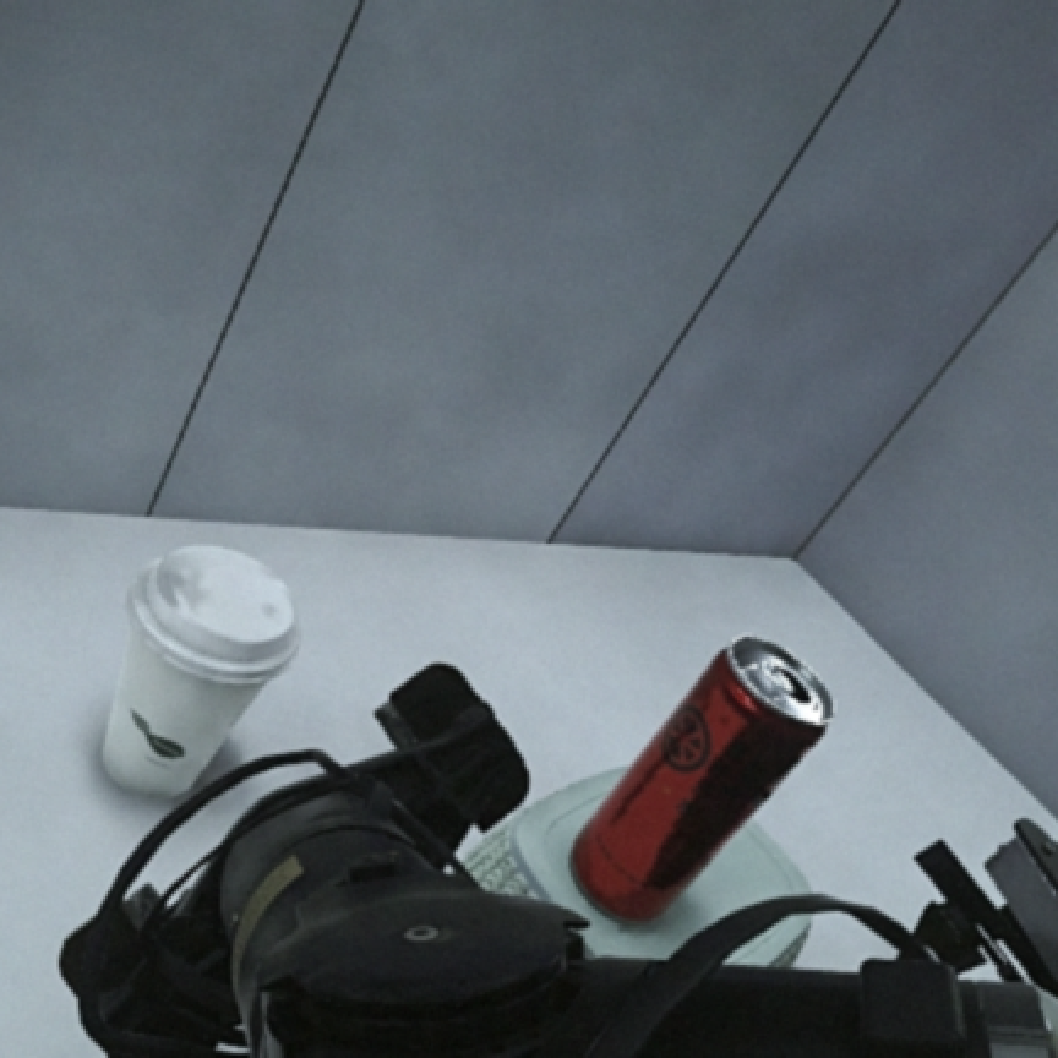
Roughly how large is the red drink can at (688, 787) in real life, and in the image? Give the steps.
Physical size: about 15.5 cm
Opposite edges: (588, 902), (800, 660)
Size in pixels = sqrt((800 - 588)^2 + (902 - 660)^2) = 322 px
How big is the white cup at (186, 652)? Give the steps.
Physical size: about 13.6 cm
Opposite edges: (103, 752), (261, 563)
Size in pixels = sqrt((261 - 103)^2 + (752 - 563)^2) = 246 px
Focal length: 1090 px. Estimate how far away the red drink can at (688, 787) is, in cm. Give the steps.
Distance = focal length * physical size / size in pixels = 1090 * 15.5 / 322 = 52.5 cm
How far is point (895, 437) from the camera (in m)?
1.208
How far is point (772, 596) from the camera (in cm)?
118.5
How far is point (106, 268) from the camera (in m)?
0.655
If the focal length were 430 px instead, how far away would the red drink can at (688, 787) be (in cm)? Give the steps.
Distance = focal length * physical size / size in pixels = 430 * 15.5 / 322 = 20.7 cm
